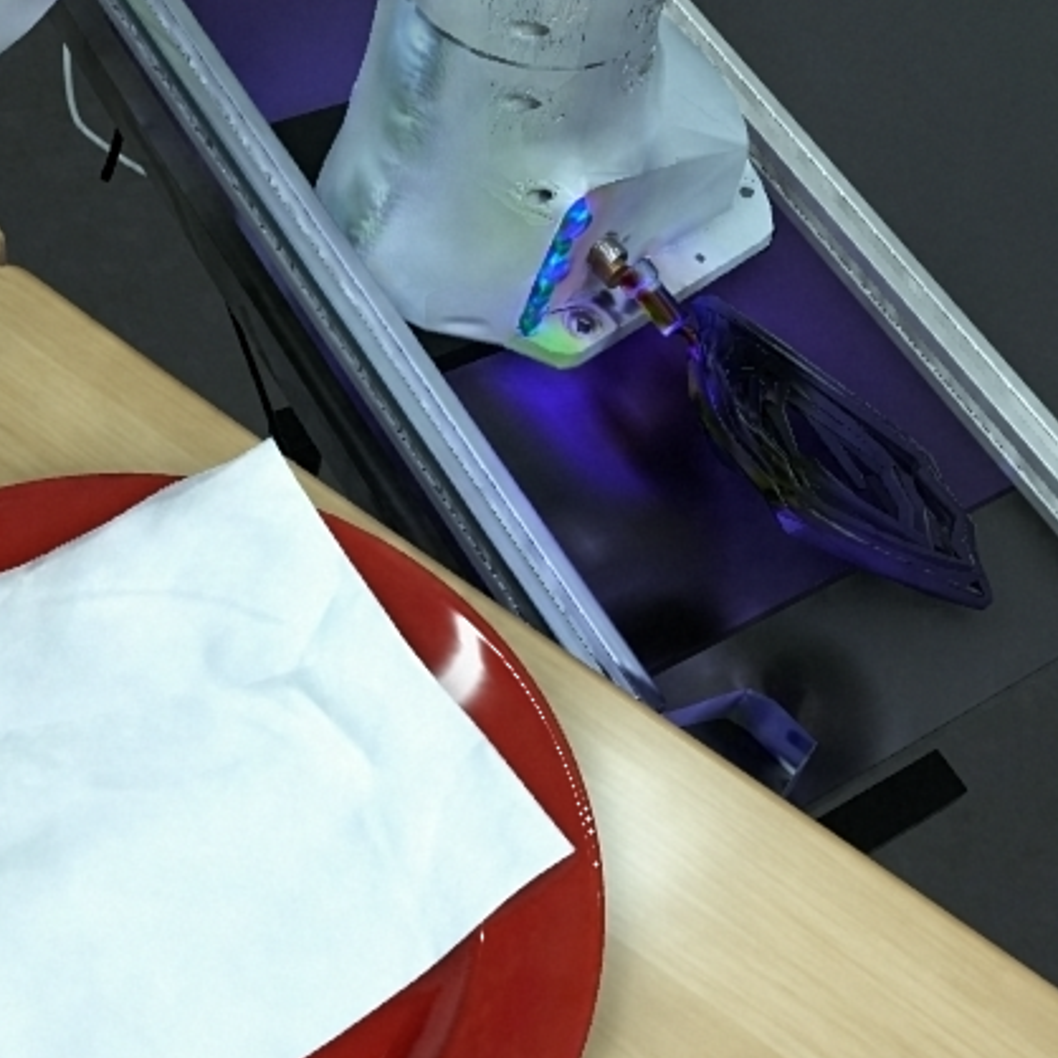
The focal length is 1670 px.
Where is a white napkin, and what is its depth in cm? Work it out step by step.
Location: (186, 790)
Opposite edges: (0, 572), (328, 1040)
Span in pixels = √((328 − 0)² + (1040 − 572)²) = 571 px
Actual span ≈ 16.7 cm
Distance from the camera = focal length × actual span / span in pixels = 1670 × 16.7 / 571 = 48.8 cm
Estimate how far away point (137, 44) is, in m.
0.777
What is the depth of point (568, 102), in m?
0.647
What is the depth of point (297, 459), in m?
1.600
